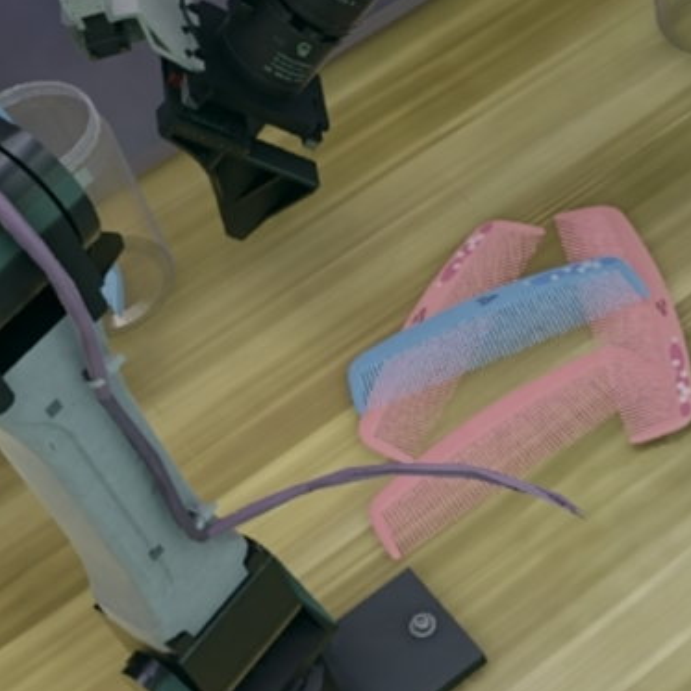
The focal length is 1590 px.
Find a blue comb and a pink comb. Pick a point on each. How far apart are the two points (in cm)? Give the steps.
Blue comb: pixel (502, 295), depth ≈ 102.8 cm
Pink comb: pixel (656, 334), depth ≈ 100.0 cm
Gap across the image ≈ 10.1 cm
Depth gap = 102.8 - 100.0 = 2.8 cm
Straight-line distance = √(gap across the image² + depth gap²) = √(10.1² + 2.8²) = 10.5 cm
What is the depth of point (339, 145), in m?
1.15
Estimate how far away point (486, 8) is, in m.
1.22
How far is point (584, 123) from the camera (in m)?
1.13
